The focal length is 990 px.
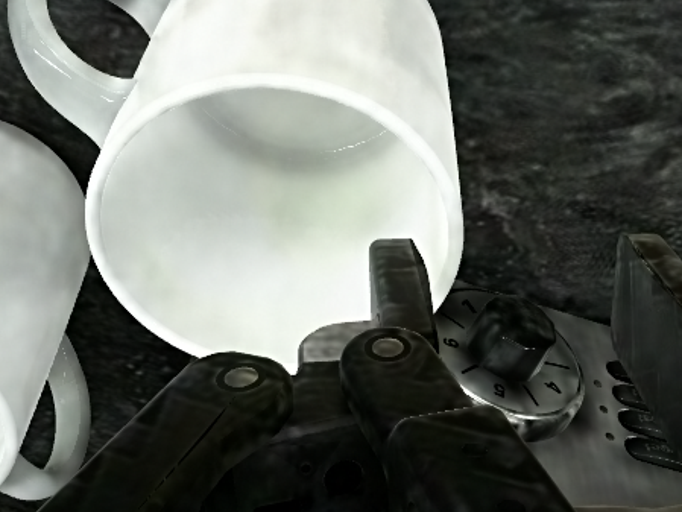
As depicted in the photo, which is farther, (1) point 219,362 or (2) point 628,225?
(2) point 628,225

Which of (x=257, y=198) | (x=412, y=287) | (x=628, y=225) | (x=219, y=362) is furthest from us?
(x=628, y=225)

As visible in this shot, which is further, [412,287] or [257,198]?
[257,198]

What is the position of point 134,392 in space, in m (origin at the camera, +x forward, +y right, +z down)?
(0.364, -0.075, 0.050)

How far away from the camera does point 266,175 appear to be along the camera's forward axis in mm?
281

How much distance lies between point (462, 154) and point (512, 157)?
15mm

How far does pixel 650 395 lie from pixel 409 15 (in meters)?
0.108

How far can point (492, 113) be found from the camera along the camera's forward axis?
0.284 metres

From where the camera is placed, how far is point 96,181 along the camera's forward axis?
194 mm

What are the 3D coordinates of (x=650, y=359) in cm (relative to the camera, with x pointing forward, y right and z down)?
(15.4, 4.8, 1.6)

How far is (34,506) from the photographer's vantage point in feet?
1.340

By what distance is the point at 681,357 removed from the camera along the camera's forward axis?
141 millimetres

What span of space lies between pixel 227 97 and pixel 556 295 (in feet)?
0.421

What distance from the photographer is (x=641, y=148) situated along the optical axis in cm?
29.0

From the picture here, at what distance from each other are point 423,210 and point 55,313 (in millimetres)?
106

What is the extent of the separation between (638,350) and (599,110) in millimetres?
137

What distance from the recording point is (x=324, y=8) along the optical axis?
0.666ft

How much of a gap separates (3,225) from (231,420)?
16.6 centimetres

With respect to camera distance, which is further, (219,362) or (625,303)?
(625,303)

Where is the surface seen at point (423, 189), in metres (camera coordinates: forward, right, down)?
(0.242, 0.020, -0.016)

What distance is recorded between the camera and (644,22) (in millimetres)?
264

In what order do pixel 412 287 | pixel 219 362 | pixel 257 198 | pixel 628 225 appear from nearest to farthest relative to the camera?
pixel 219 362 → pixel 412 287 → pixel 257 198 → pixel 628 225

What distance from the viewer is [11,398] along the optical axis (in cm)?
24.0
